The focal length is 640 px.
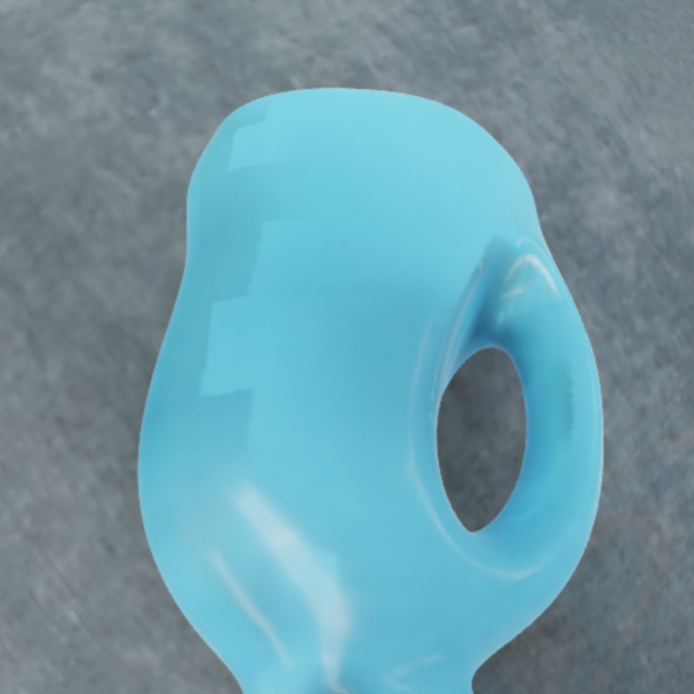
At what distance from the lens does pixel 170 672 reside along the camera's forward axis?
26.2cm

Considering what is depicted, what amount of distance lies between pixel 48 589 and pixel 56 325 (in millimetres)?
130

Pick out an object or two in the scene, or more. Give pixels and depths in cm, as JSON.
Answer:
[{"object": "blue detergent bottle", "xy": [295, 402], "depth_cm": 14.8}]

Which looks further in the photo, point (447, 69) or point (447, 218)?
point (447, 69)

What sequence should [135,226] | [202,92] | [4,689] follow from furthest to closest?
1. [202,92]
2. [135,226]
3. [4,689]

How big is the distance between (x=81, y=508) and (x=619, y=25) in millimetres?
513

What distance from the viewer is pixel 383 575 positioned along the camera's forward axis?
0.123 m

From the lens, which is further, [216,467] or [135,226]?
[135,226]

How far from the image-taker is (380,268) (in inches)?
7.08

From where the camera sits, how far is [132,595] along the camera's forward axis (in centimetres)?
26.8

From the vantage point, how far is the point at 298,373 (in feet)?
0.503

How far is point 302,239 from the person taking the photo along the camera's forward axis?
187 millimetres

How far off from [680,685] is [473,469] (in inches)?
7.73

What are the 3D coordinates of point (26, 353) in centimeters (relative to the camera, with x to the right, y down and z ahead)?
(-15.8, -0.2, 28.9)

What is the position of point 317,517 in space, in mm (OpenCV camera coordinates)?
(-6, 36, 129)

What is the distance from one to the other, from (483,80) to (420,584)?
358 mm

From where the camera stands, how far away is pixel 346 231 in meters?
0.190

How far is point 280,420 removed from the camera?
14.4 cm
